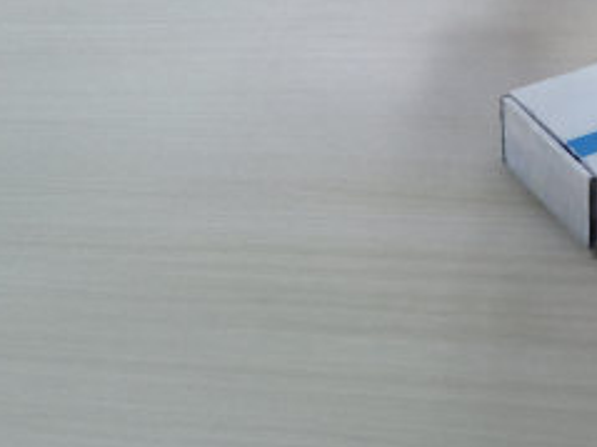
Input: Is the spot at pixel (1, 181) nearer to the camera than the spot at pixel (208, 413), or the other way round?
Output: spot at pixel (208, 413)
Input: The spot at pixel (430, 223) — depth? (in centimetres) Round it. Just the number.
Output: 73
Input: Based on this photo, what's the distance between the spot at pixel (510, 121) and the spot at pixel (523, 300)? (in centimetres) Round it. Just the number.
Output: 11
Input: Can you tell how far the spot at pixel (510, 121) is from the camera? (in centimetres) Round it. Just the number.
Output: 73
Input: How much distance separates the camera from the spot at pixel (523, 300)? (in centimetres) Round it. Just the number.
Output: 67
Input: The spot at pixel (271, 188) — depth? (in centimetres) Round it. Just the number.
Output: 77
